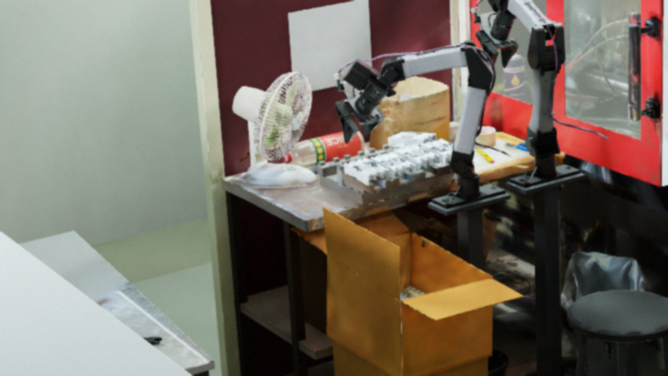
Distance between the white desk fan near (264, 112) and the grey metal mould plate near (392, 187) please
0.49 m
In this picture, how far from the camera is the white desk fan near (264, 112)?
4.96 m
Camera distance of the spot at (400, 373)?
4.42 m
